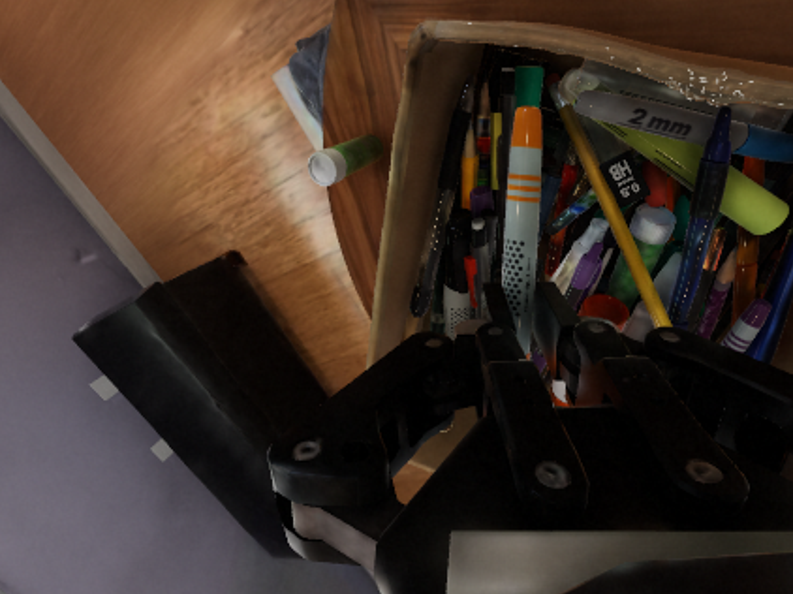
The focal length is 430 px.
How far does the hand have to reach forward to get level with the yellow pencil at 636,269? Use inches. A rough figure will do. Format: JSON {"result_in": 2}
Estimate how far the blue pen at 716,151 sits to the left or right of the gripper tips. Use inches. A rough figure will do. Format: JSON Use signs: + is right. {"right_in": 3}
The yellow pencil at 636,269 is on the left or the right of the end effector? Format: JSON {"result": "right"}
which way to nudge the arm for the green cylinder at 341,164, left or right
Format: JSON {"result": "left"}
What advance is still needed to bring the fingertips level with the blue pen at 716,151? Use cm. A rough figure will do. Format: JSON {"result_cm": 3}
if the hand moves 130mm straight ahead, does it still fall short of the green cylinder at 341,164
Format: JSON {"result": false}
